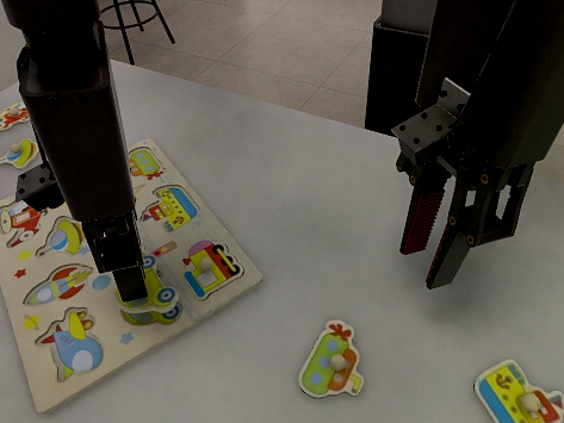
[request] Please identify which of point column 285, row 404 and point column 451, row 238 is nearest the camera.
[reply] point column 451, row 238
[request] Please identify which of point column 535, row 167 and point column 508, row 129 is nearest the camera.
[reply] point column 508, row 129
[request] Please identify which of point column 185, row 165 and point column 212, row 406 is nearest the camera.
[reply] point column 212, row 406
[request] Is distance camera to point column 208, row 132 smaller than 50cm? Yes or no?
[reply] no
[request] how far point column 208, row 132 from point column 212, row 406
Answer in centimetres. Round it.
[reply] 39cm
[request] I'm wondering how far point column 535, row 167 is from point column 285, row 404. Answer in centimetres. Round it.
[reply] 157cm
